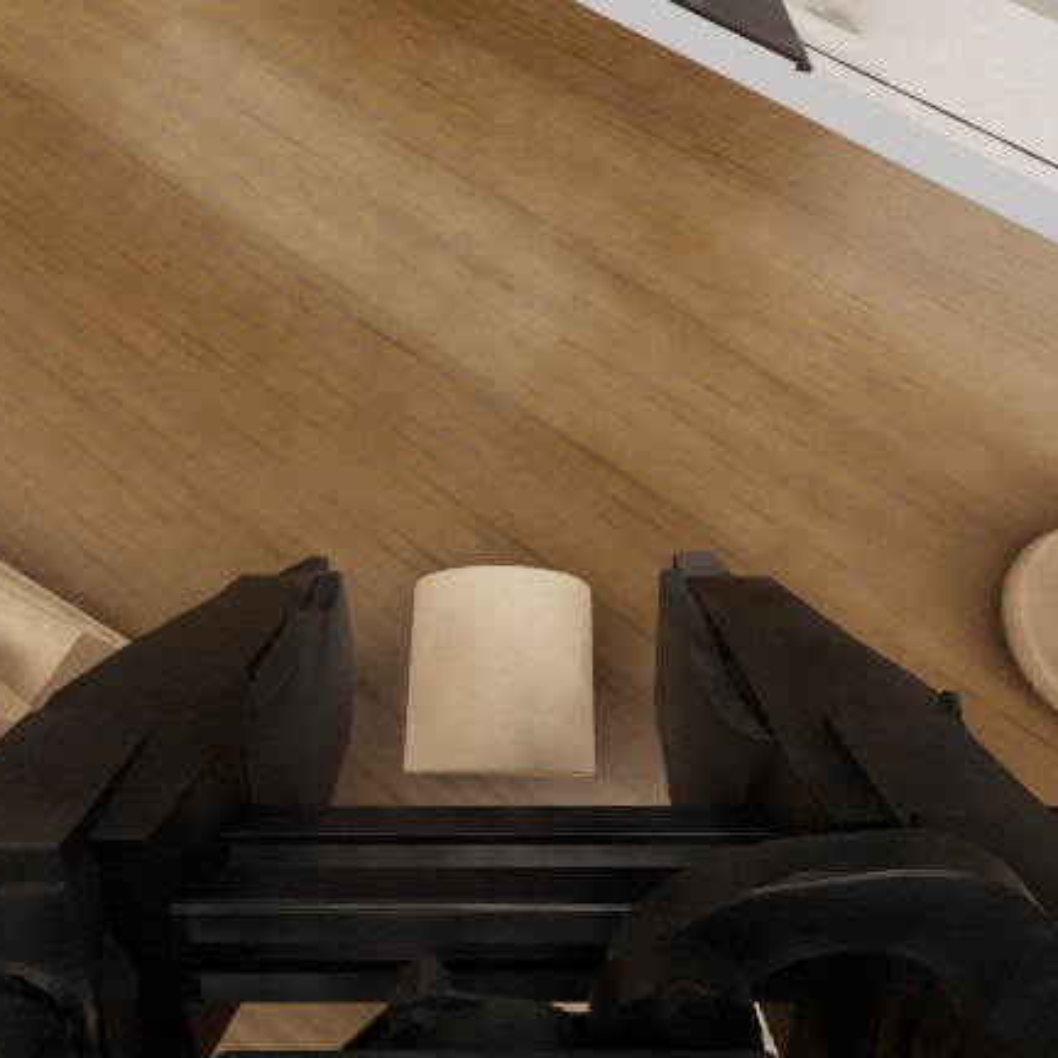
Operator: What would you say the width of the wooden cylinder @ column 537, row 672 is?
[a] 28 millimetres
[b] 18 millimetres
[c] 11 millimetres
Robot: a
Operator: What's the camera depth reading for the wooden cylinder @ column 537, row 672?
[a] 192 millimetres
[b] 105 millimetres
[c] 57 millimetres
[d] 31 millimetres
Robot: b
